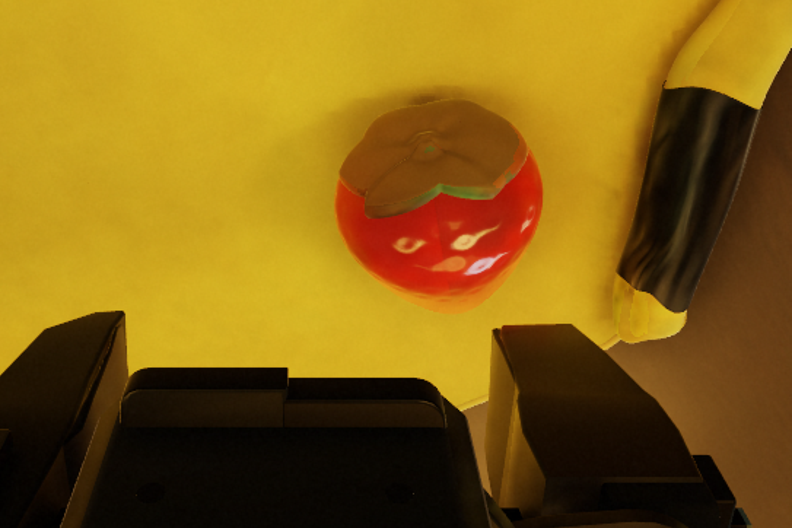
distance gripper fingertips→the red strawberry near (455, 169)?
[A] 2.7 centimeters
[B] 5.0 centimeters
[B]
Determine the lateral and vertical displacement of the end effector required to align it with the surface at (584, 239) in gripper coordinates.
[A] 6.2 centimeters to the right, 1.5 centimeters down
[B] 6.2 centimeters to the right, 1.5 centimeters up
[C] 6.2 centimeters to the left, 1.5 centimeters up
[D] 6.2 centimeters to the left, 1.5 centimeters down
[A]
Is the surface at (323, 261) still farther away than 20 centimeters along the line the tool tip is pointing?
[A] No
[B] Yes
[A]
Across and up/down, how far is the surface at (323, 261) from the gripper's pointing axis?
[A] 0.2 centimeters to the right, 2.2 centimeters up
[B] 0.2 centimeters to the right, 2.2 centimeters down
[B]
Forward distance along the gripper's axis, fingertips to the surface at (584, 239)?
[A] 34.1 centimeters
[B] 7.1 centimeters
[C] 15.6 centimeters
[B]
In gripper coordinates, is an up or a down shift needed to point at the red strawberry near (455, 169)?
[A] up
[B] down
[A]
